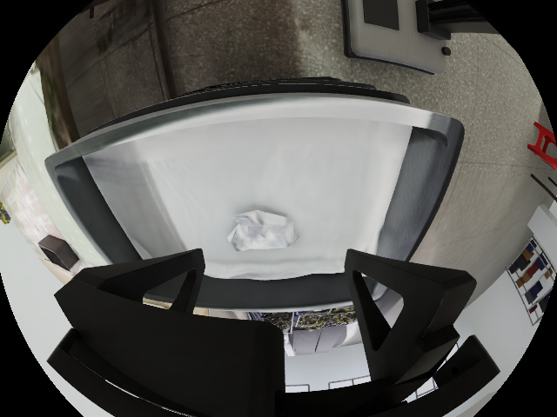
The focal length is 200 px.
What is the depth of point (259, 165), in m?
0.226
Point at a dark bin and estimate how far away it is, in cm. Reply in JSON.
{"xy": [64, 253], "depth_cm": 36.7}
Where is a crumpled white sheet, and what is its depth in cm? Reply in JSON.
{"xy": [262, 236], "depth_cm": 28.5}
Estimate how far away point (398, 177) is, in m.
0.213
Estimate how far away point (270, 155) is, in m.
0.217
